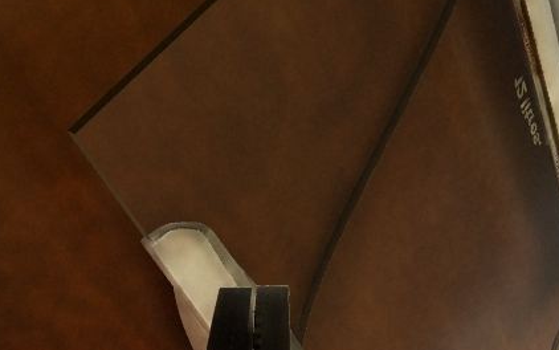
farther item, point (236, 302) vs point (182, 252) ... Point (182, 252).
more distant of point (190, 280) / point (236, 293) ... Point (190, 280).
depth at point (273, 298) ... 18 centimetres.
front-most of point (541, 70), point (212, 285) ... Point (212, 285).
